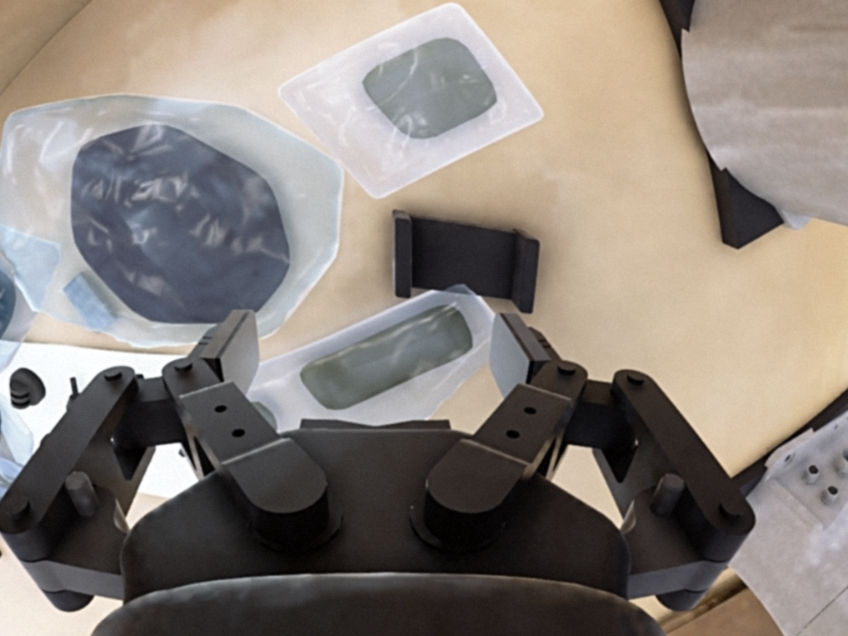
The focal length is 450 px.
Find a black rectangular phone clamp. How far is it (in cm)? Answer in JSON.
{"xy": [499, 269], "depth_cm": 20.3}
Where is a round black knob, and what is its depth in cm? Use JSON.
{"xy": [24, 396], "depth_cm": 21.1}
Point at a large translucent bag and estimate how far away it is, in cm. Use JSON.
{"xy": [195, 209], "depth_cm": 17.0}
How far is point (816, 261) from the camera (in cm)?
21.8
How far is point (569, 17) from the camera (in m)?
0.166
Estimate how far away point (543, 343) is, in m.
0.133
